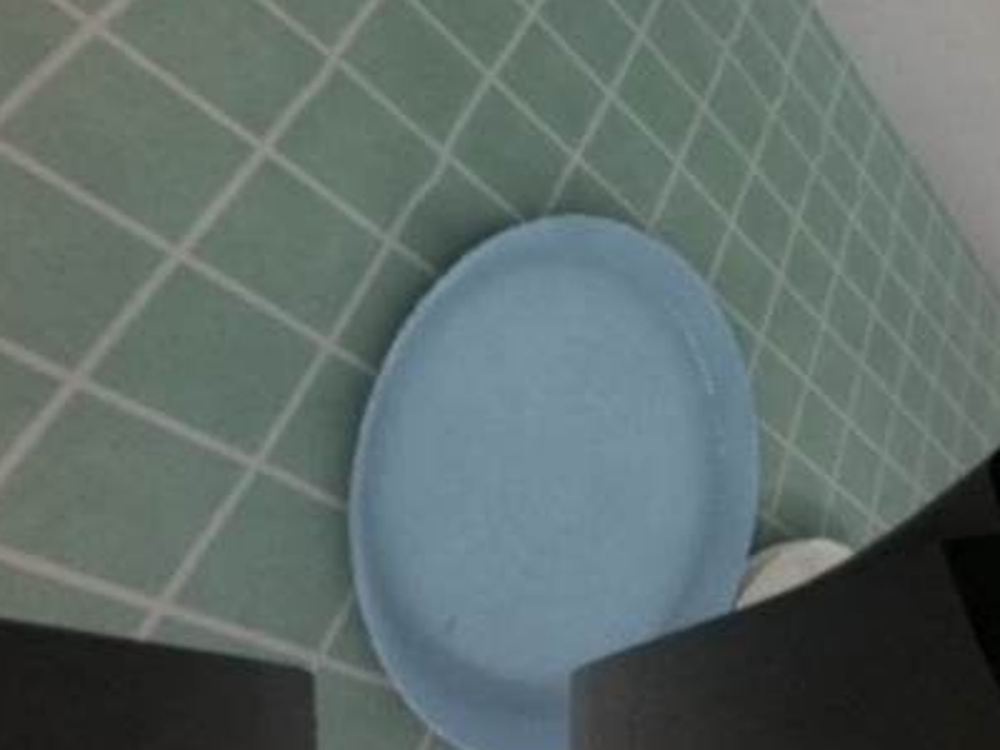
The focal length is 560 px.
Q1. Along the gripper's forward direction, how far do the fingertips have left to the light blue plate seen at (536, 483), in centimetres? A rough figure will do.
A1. Approx. 13 cm.

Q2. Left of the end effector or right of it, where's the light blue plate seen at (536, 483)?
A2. Right.

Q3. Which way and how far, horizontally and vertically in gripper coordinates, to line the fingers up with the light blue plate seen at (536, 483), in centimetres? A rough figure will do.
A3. 2 cm right, 3 cm down.

